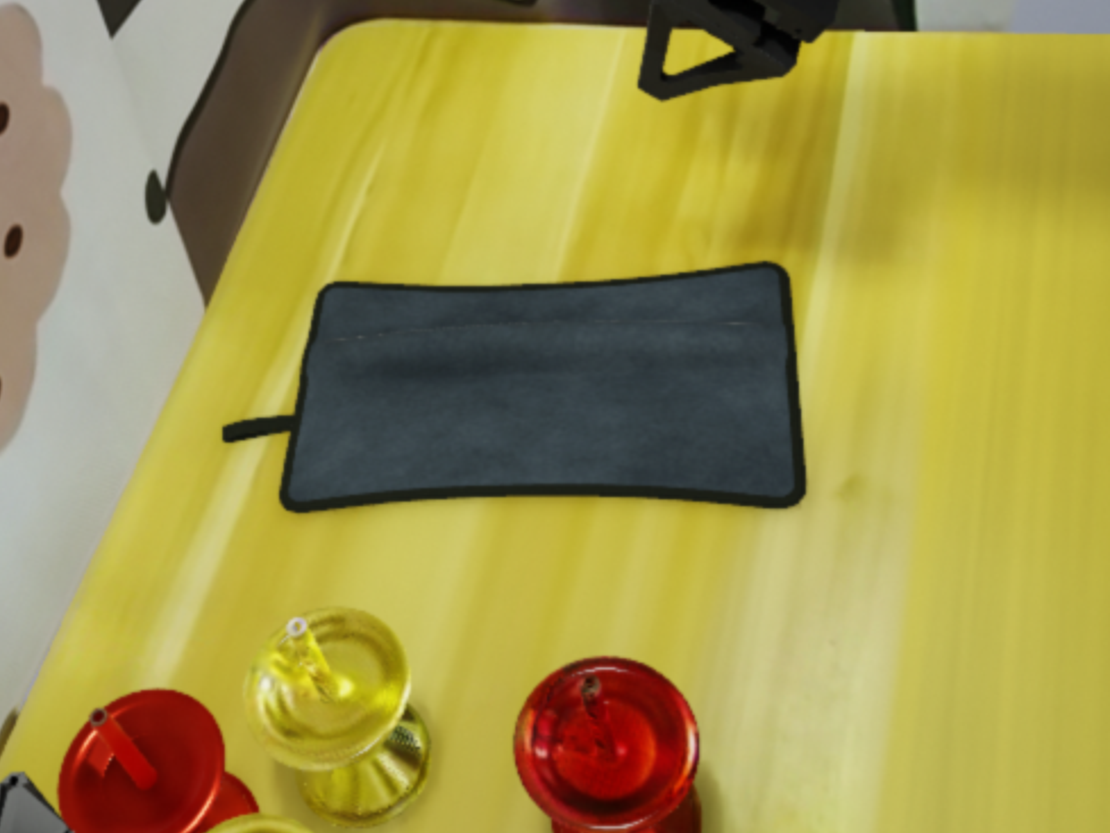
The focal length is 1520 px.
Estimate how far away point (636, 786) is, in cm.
59.3
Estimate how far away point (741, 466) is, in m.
0.75
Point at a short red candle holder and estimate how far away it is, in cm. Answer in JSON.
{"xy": [627, 750], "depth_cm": 60.3}
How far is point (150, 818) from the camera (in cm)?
62.8
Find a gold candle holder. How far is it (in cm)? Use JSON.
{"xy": [352, 736], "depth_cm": 63.0}
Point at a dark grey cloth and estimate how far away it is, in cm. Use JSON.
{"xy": [566, 409], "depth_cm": 79.8}
